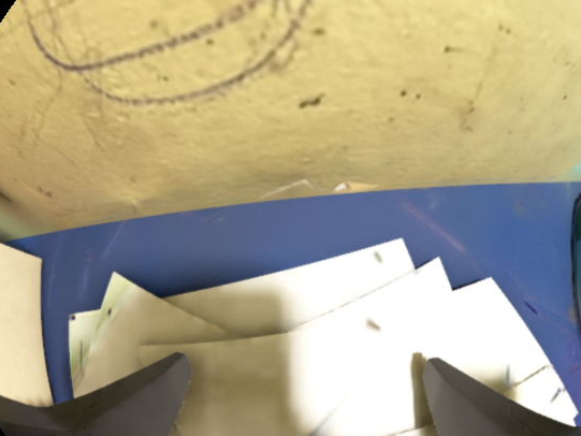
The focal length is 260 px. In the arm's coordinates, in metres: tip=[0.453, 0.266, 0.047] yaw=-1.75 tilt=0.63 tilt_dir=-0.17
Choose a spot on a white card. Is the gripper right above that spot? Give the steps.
White card: at (410, 286)
Where the gripper would land: (305, 373)
Offset right in the picture ≈ 0.044 m
Offset up in the picture ≈ 0.035 m
Picture right, in the arm's axes = (cos(yaw), sin(yaw)) = (cos(-1.75), sin(-1.75)) = (-0.178, -0.984)
Picture up, in the arm's axes = (-sin(yaw), cos(yaw)) = (0.984, -0.178)
Move = offset right × picture right + offset up × picture up = 0.044 × (-0.178, -0.984) + 0.035 × (0.984, -0.178) = (0.027, -0.050) m
New position = tip + move = (0.453, 0.266) + (0.027, -0.050) = (0.480, 0.216) m
Distance to move = √(0.027² + (-0.050)²) = 0.057 m
Lined up (within 0.02 m)? 0.057 ≥ 0.02, so no
